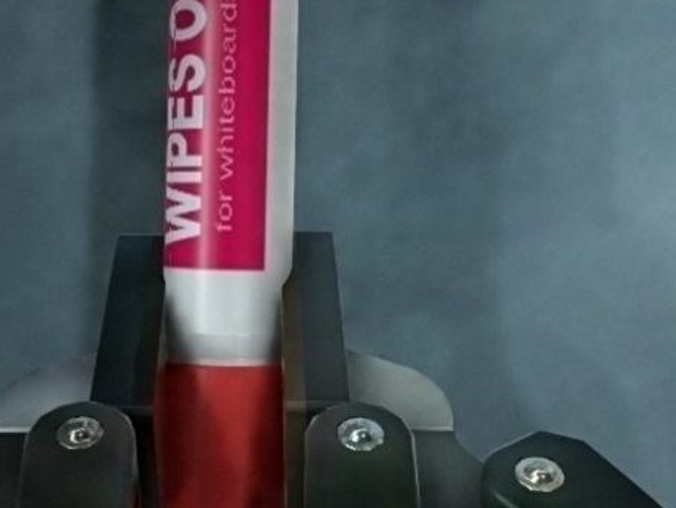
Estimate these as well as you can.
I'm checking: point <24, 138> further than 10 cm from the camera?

yes

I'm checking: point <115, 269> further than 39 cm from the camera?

no

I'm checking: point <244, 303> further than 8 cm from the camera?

yes

